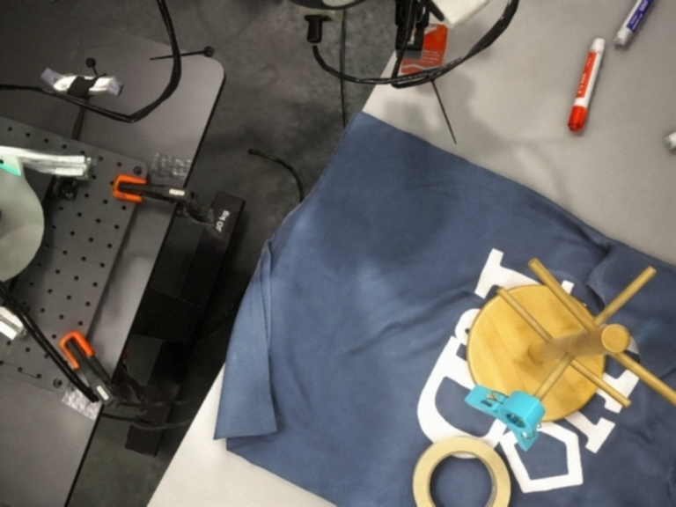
(1) Roughly how far is pixel 288,407 from pixel 531,221 in the actual scene?
Solution: 37.5 cm.
(2) Next: depth of pixel 288,407 minus depth of the light blue clothespin seen at 533,415.
Solution: 26.9 cm.
(3) Guess how far the wooden stand seen at 522,345 is from the lens.
Solution: 98.5 cm.
(4) How far are pixel 604,47 and the wooden stand seen at 522,345 from each other?
Solution: 39.1 cm.
(5) How far away from the viewer does the red marker seen at 586,89 sit?
Solution: 102.5 cm.
(6) Give the depth of the blue marker seen at 642,7 relative to the camera.
Solution: 103.8 cm.
(7) how far away is pixel 333,15 from the camera in this shot
Solution: 73.9 cm.
(8) So how far away from us is pixel 531,221 in this picture?
Solution: 101.5 cm.
